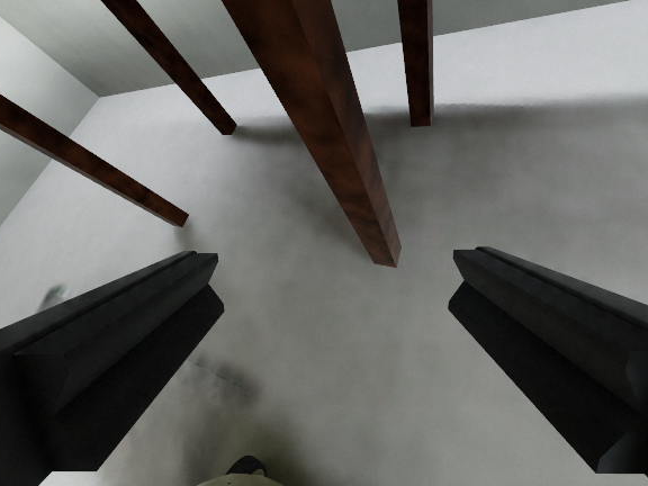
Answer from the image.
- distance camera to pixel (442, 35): 115.8 cm.
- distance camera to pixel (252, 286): 97.2 cm.
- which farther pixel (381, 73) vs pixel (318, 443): Pixel (381, 73).
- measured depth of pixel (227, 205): 120.4 cm.
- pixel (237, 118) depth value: 147.1 cm.
